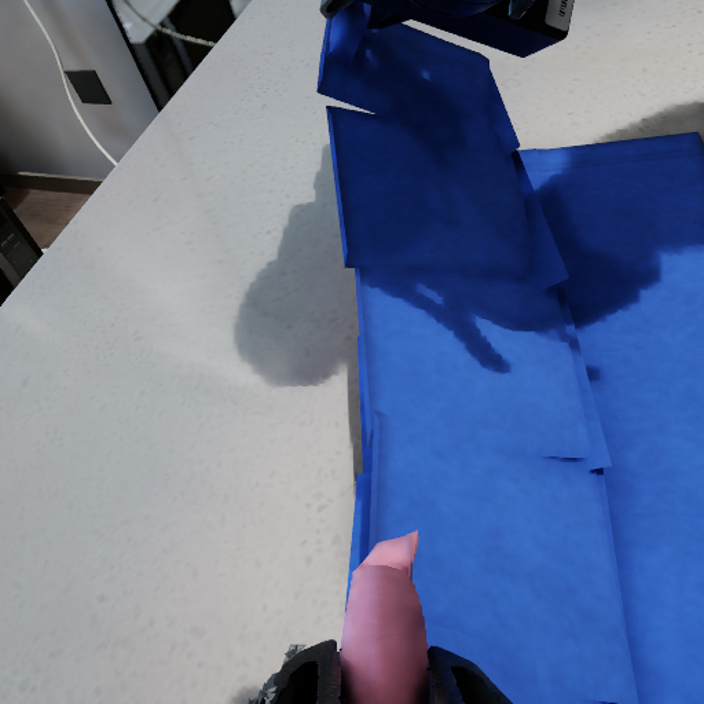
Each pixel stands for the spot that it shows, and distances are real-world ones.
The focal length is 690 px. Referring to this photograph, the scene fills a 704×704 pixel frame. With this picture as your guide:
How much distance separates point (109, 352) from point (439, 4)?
0.226m

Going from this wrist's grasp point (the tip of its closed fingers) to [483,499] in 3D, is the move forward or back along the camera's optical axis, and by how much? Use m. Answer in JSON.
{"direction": "forward", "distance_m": 0.106}

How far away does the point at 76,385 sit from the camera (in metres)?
0.337

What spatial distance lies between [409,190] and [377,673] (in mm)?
217

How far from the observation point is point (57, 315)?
0.372 m

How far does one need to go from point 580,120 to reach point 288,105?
0.615 feet

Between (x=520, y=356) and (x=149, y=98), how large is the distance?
1563 mm

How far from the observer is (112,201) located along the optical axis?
428 millimetres

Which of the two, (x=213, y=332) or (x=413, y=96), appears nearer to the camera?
(x=413, y=96)

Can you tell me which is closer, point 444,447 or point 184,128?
point 444,447

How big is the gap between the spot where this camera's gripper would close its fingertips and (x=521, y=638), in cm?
10.0

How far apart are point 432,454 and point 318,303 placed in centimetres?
13.6

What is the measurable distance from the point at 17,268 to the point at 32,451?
1461 mm

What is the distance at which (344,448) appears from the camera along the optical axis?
0.284m

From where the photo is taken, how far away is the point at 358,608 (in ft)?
0.349

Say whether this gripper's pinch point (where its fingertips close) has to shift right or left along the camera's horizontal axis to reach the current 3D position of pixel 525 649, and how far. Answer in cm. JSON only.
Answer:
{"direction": "right", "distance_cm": 4.5}

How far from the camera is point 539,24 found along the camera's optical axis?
239 millimetres

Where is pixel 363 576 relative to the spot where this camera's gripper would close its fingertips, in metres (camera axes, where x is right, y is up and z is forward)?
(-0.002, 0.014, 0.002)

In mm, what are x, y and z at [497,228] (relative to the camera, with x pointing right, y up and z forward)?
(60, 51, 283)

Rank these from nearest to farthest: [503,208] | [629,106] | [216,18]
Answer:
[503,208], [629,106], [216,18]

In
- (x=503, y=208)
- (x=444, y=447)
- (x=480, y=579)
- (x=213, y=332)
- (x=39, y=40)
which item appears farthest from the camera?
(x=39, y=40)

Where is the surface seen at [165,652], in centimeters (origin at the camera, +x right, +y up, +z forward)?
(-6.7, -10.8, 24.7)

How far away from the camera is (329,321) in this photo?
1.080ft

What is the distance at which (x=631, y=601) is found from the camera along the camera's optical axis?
0.221 metres

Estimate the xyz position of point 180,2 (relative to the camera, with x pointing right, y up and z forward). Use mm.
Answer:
(-337, 688, 1353)

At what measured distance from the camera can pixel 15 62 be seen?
1659mm

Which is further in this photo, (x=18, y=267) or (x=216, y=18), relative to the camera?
(x=18, y=267)
